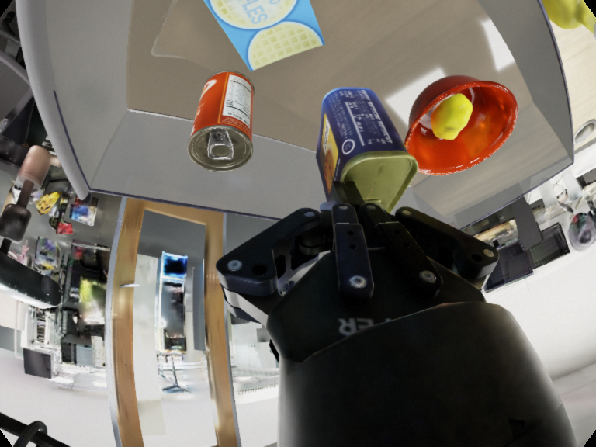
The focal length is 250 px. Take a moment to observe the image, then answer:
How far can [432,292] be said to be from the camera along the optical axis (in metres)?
0.072

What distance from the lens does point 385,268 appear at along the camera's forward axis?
89 mm

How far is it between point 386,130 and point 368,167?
30mm

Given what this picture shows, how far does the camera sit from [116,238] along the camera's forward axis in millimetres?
1473

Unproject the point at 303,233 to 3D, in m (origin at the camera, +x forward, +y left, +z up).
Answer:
(0.121, -0.003, -0.005)

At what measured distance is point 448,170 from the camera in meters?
0.296

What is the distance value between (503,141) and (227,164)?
0.334 m

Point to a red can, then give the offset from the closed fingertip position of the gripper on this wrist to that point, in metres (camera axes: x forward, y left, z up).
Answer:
(225, 138), offset (0.007, 0.086, 0.045)

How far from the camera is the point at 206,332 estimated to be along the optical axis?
1.712m

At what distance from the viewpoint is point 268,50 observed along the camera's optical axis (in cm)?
17.0

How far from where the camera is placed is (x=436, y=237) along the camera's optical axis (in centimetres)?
10.8

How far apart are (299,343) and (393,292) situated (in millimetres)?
36

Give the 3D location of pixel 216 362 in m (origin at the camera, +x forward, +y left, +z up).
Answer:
(1.647, 0.624, -1.072)

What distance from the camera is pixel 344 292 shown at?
0.073 m

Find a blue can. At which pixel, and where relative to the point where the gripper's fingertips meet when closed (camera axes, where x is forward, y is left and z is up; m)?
(370,157), offset (-0.031, -0.013, 0.018)

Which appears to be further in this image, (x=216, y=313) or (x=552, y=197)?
(x=216, y=313)

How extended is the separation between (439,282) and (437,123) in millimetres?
204

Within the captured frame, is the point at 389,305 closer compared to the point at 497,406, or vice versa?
the point at 497,406

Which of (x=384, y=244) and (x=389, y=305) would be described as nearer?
(x=389, y=305)
